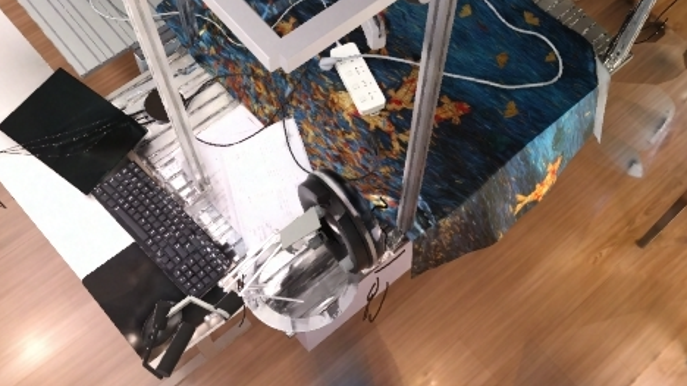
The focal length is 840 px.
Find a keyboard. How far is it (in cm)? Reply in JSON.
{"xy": [148, 201], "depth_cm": 200.6}
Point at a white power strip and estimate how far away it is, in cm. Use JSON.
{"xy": [357, 78], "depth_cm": 218.8}
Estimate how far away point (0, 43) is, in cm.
222.2
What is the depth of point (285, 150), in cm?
209.7
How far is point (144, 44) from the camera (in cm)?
144.9
